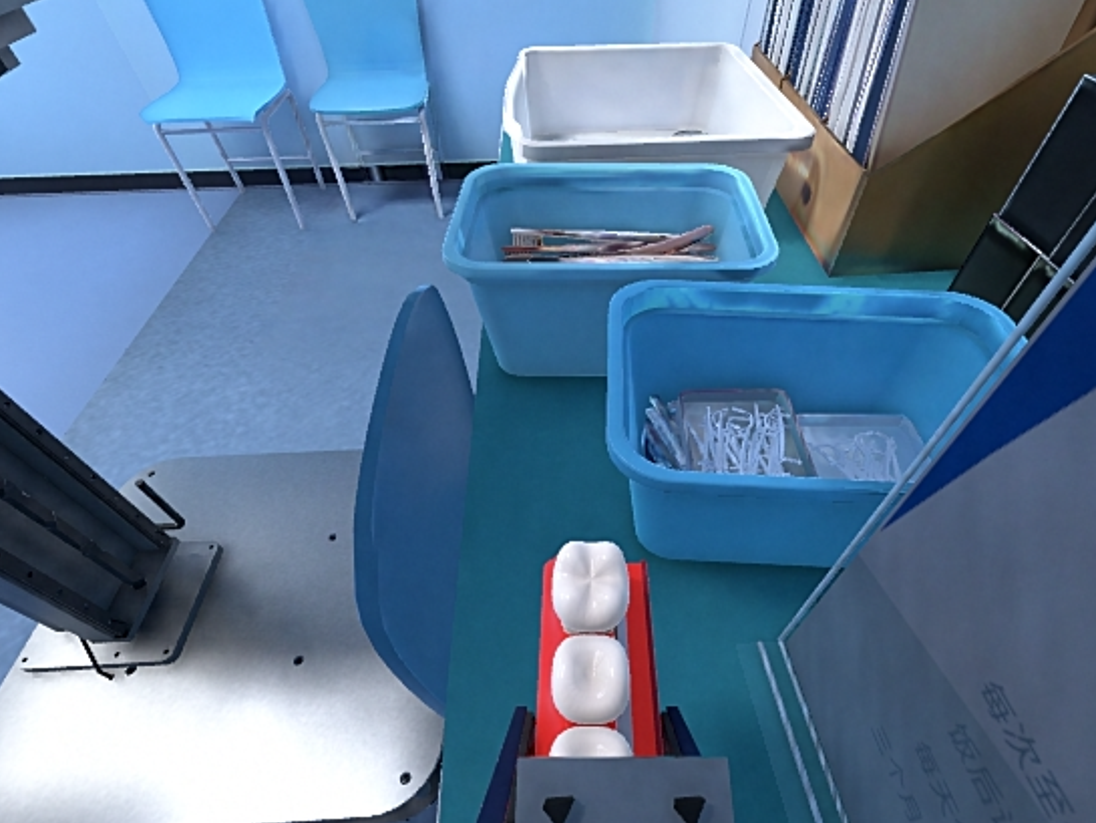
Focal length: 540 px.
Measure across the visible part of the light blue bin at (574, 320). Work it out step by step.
Actual span ~ 21.0 cm
Edges: (450, 269), (770, 269)
Span in pixels = 770 - 450 = 320 px
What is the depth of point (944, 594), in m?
0.179
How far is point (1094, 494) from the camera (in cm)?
12.8
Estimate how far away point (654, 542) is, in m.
0.328
